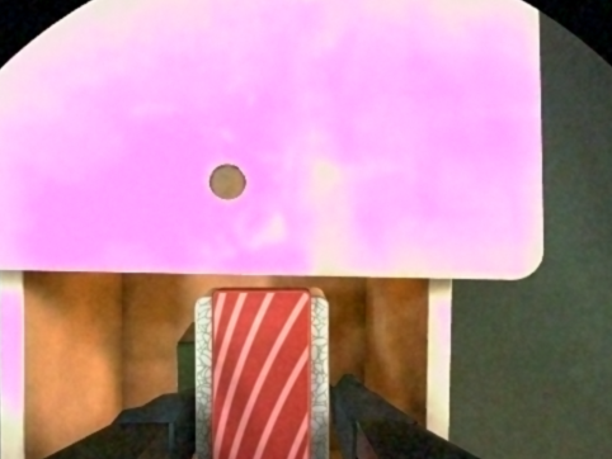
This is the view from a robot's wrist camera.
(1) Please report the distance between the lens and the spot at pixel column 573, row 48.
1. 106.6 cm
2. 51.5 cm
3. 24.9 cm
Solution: 3
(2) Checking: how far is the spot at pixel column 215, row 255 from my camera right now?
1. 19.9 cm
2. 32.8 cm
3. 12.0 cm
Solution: 3
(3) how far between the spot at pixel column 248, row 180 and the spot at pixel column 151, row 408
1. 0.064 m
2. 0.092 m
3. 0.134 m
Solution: 1
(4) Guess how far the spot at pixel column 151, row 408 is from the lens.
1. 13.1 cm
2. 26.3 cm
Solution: 1
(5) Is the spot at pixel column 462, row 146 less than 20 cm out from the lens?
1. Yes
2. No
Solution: 1
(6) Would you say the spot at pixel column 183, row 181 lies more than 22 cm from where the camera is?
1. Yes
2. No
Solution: 2
